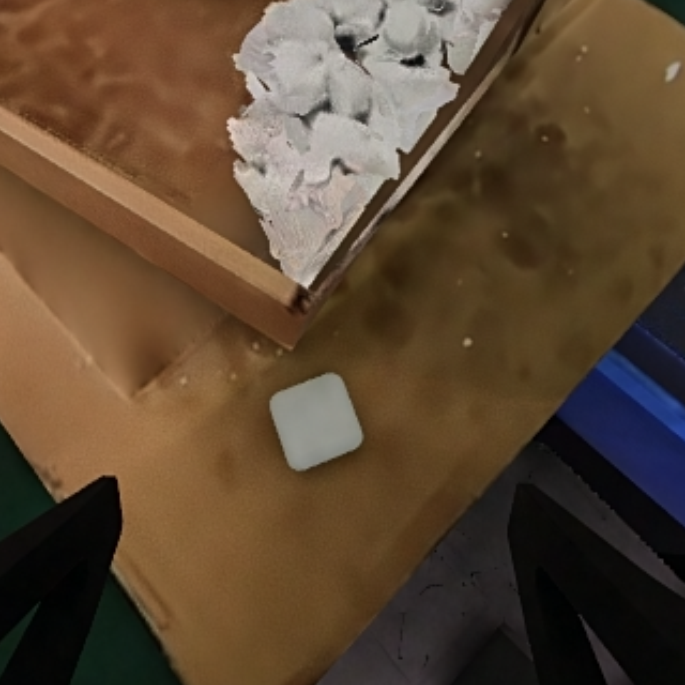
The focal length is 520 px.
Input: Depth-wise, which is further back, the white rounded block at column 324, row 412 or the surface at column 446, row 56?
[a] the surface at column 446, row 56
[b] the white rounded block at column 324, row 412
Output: a
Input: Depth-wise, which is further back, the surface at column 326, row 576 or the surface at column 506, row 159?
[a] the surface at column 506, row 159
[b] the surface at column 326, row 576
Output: a
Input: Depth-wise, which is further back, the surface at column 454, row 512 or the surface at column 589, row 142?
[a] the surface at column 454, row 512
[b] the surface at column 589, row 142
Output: b
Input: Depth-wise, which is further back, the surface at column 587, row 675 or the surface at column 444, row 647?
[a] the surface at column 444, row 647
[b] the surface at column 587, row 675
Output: a
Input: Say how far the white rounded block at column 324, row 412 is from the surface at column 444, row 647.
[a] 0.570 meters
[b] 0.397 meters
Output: a
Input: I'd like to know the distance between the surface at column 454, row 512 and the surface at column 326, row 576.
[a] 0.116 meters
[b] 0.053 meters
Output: b
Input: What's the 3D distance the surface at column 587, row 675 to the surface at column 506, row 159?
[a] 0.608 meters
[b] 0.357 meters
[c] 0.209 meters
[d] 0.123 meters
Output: c
